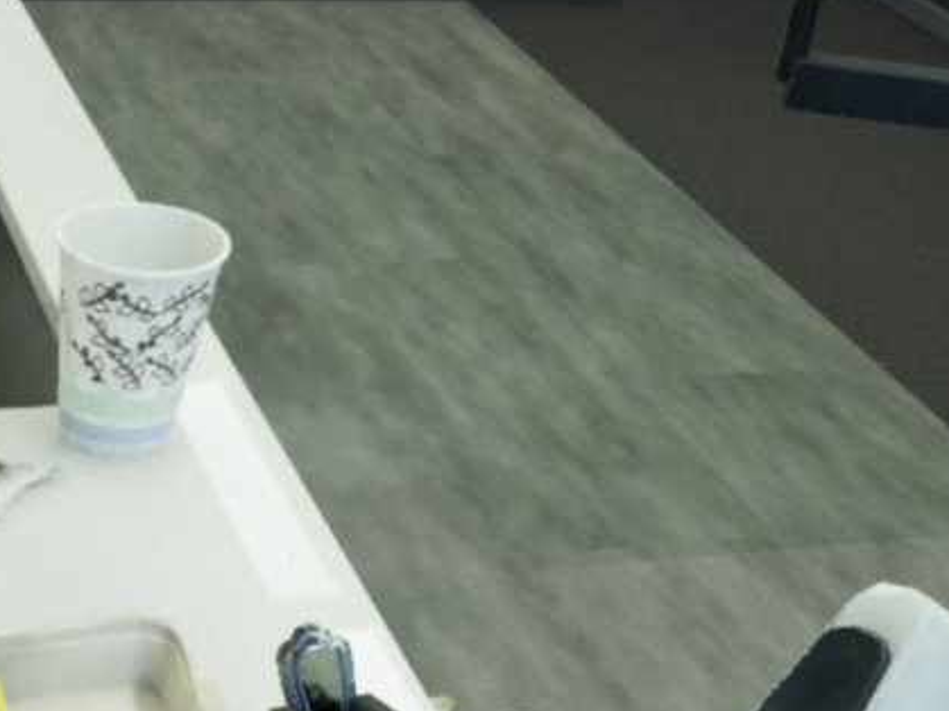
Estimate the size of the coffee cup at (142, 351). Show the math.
Real span ≈ 13.2 cm
Edge pixels: (142, 203), (142, 456)
Span in pixels = 456 - 203 = 253 px
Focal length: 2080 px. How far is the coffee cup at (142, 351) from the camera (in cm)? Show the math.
Distance = focal length * real span / span in pixels = 2080 * 13.2 / 253 = 108.5 cm
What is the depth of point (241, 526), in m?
1.038
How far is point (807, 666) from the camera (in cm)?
37.4
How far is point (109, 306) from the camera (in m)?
1.028
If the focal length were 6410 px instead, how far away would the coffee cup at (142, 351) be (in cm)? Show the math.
Distance = focal length * real span / span in pixels = 6410 * 13.2 / 253 = 334.4 cm
